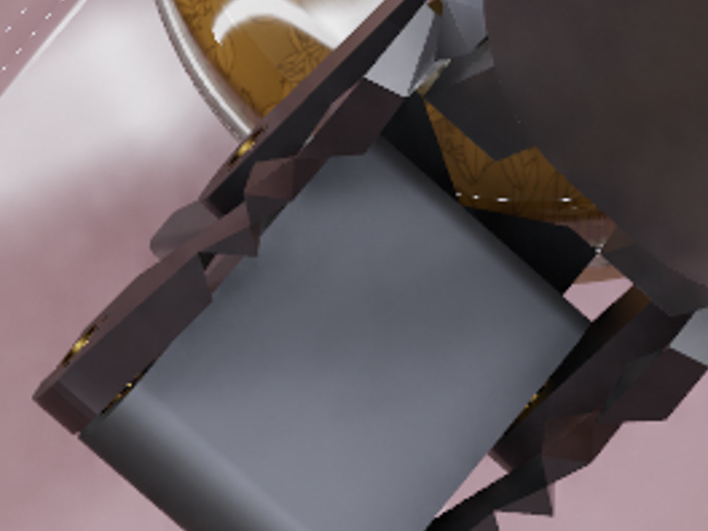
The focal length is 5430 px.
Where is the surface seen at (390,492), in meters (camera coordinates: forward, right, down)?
(0.405, 0.003, 0.017)

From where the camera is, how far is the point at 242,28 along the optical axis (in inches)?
18.11

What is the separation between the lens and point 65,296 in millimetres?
526

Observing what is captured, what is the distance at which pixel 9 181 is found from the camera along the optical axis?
529mm

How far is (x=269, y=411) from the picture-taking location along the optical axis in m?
0.403

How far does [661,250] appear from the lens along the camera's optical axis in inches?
14.26

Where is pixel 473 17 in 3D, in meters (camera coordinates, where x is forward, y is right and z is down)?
(0.374, 0.008, -0.017)

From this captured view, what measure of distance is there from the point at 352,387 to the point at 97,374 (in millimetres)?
19

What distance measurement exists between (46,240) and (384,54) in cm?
15.1

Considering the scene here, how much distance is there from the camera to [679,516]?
517 mm

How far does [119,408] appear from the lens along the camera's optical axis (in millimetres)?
401

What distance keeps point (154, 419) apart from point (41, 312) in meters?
0.125

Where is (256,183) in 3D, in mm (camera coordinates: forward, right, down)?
(391, -7, -6)

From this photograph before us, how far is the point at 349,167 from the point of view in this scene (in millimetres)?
406

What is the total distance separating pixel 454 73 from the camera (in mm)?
379
